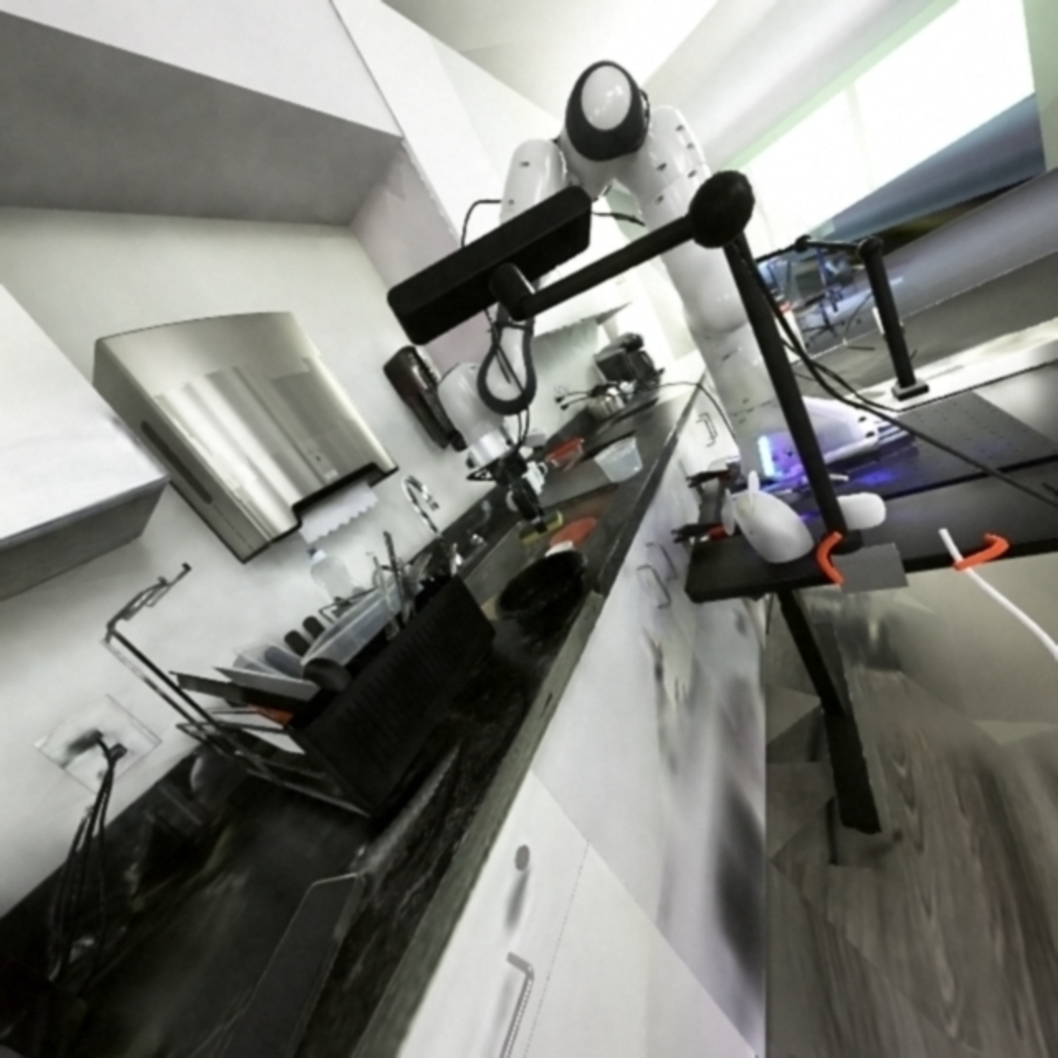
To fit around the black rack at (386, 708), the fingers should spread 0.127 m.
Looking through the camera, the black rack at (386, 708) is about 0.412 m away.
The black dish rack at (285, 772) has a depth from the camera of 0.612 m.
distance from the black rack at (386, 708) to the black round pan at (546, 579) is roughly 0.380 m
